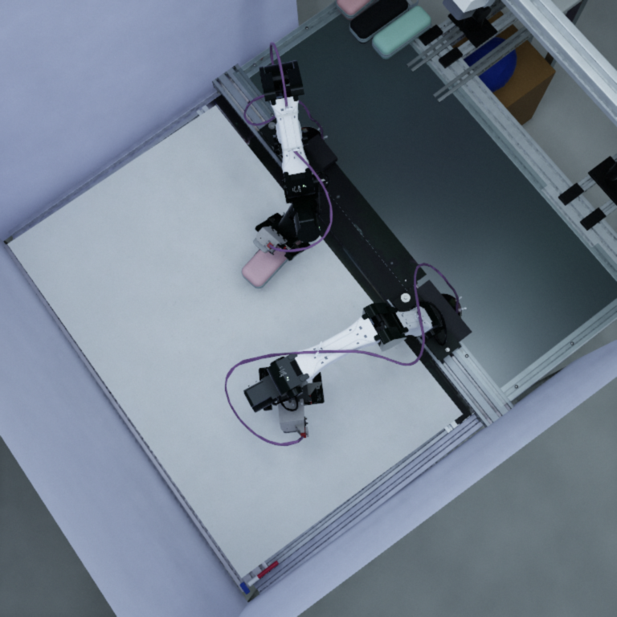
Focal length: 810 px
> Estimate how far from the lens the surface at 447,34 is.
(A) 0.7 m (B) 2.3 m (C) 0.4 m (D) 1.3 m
B
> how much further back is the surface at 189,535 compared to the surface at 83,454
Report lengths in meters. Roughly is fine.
0.4 m
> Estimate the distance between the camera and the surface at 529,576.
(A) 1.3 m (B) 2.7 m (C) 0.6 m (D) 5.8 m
B
